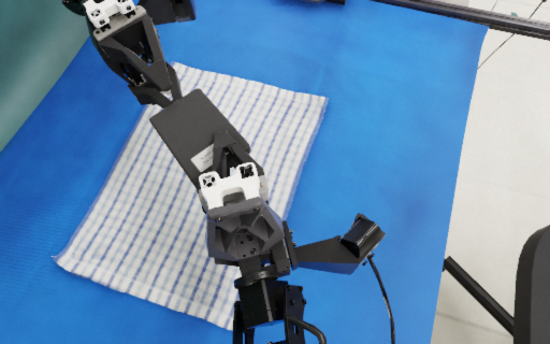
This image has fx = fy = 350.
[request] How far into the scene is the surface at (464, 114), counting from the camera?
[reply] 54.6 cm
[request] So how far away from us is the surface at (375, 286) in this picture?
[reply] 44.2 cm
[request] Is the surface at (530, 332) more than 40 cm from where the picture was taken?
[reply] yes
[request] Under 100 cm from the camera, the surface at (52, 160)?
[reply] yes
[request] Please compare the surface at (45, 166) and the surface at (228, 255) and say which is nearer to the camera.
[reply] the surface at (228, 255)
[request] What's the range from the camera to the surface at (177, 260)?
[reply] 46.4 cm
